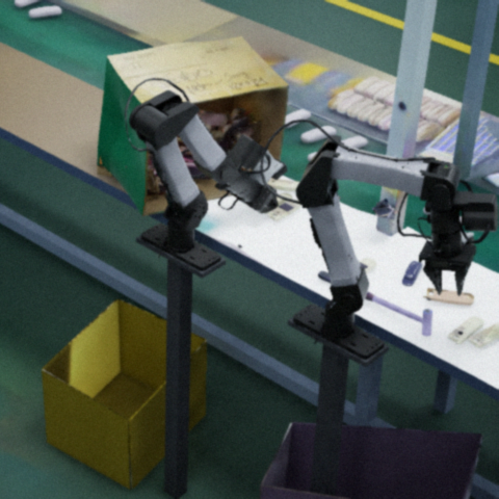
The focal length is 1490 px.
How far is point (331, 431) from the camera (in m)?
3.289
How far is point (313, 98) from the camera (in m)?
4.053
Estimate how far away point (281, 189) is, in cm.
365.0
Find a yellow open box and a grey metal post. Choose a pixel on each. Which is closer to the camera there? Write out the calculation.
Yellow open box: pixel (102, 393), depth ≈ 420.9 cm
Grey metal post: pixel (409, 76), depth ≈ 326.8 cm
Comparison: 326.8 < 420.9
Closer to the camera: grey metal post
